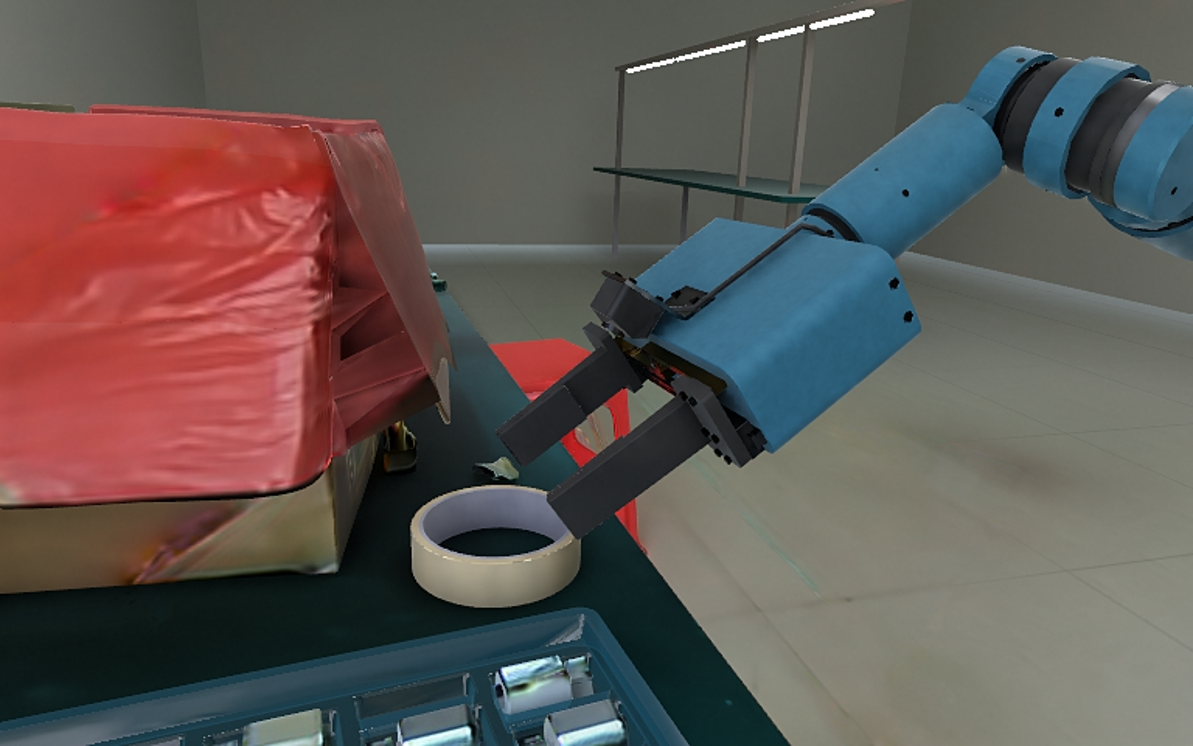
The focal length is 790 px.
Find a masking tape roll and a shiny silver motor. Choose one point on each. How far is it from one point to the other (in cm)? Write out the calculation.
Masking tape roll: pixel (493, 510), depth: about 45.1 cm
Shiny silver motor: pixel (524, 687), depth: about 29.7 cm
Offset in the image plane: about 5.1 cm
Depth offset = 45.1 - 29.7 = 15.4 cm
Total distance = sqrt(offset in the image plane^2 + depth offset^2) = sqrt(5.1^2 + 15.4^2) = 16.2 cm
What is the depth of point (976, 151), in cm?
37.5
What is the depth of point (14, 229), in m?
0.306
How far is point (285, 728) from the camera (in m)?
0.272
